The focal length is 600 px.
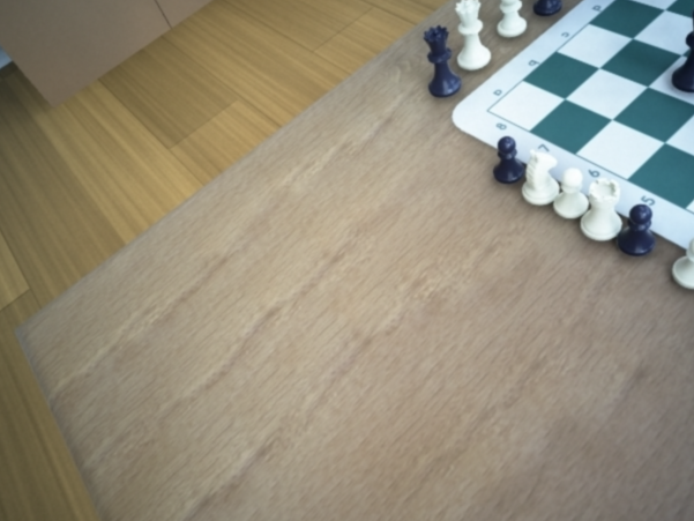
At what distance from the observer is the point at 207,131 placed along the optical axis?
1.766m

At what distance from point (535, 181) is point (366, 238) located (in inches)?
4.52

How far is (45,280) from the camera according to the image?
1.588 meters

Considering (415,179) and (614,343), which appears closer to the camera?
(614,343)

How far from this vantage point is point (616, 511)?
28.2 cm

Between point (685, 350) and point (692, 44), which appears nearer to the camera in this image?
point (685, 350)

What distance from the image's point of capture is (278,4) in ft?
6.769

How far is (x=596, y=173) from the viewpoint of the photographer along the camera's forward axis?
38.9 centimetres

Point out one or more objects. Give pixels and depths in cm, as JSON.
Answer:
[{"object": "white bishop", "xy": [512, 28], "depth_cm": 48.4}, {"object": "white chessman", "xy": [472, 45], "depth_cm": 46.7}]

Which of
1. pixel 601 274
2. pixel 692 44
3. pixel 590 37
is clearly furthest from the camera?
pixel 590 37

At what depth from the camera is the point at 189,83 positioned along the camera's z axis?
1.931m

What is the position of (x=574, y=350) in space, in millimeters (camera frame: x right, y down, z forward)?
(124, 49, 330)

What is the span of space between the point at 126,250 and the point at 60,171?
1.571 metres

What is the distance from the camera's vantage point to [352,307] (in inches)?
15.09

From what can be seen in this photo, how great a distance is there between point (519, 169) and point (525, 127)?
4.5cm

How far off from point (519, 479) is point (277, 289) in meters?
0.192

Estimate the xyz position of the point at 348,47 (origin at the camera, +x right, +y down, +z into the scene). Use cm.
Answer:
(0.3, -64.0, 181.4)

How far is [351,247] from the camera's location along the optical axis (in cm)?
41.1
